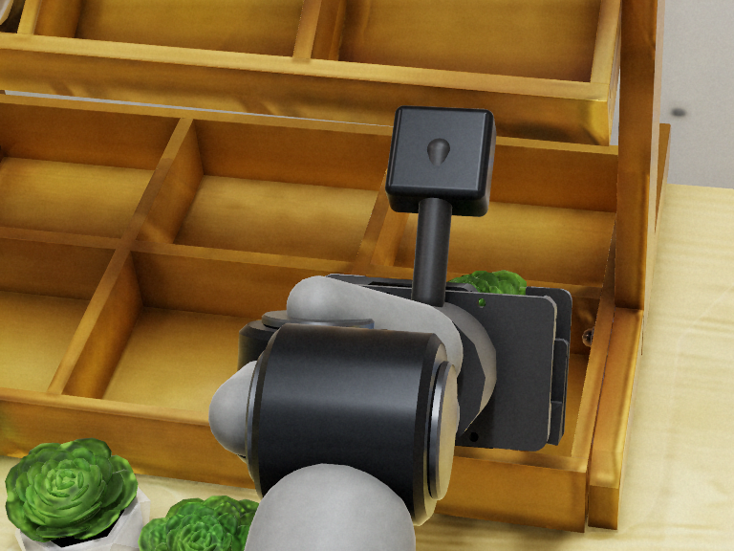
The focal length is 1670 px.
Is pixel <83, 363> nearer to the camera than pixel <93, 134>, or the other way round?
A) pixel <83, 363>
B) pixel <93, 134>
A
which of pixel <511, 327> and pixel <298, 413> does the camera see from farther away
A) pixel <298, 413>
B) pixel <511, 327>
B
Work out which of pixel <174, 210> and pixel <188, 529> is closer to the camera.
A) pixel <188, 529>
B) pixel <174, 210>
A
What's the camera depth reading for pixel <23, 115>?
A) 658 mm
B) 1027 mm
C) 2504 mm
D) 1603 mm
B
Pixel <23, 115> from pixel <298, 413>, distance?
A) 309 mm
B) 548 mm
B
Pixel <511, 327> and pixel <83, 363>: distance?
A) 131 mm
B) 266 mm
C) 187 mm
D) 92 mm
B
Measure pixel <93, 134> to pixel <174, 210>, straight line.
A) 54 mm
B) 85 mm
C) 134 mm
D) 211 mm
B
